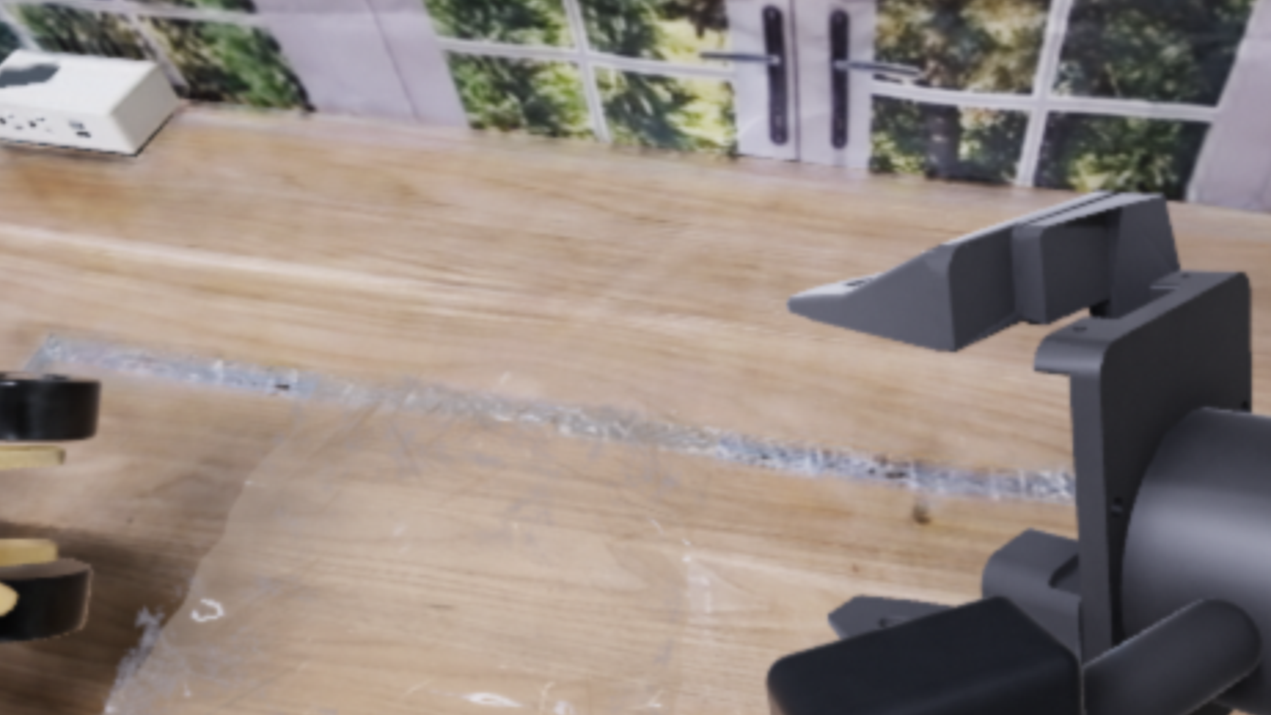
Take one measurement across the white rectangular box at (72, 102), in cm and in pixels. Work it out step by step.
True size ≈ 8.1 cm
Edges: (68, 147), (77, 55)
Apparent size = sqrt((77 - 68)^2 + (147 - 55)^2) = 92 px
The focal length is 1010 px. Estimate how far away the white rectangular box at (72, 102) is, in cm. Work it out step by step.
Distance from the camera = focal length * true size / apparent size = 1010 * 8.1 / 92 = 88.9 cm
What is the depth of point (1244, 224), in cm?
73.5
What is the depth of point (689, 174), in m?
0.800
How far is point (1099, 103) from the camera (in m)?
0.699
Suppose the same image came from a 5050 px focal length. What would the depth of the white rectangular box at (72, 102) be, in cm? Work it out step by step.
Distance from the camera = focal length * true size / apparent size = 5050 * 8.1 / 92 = 444.6 cm
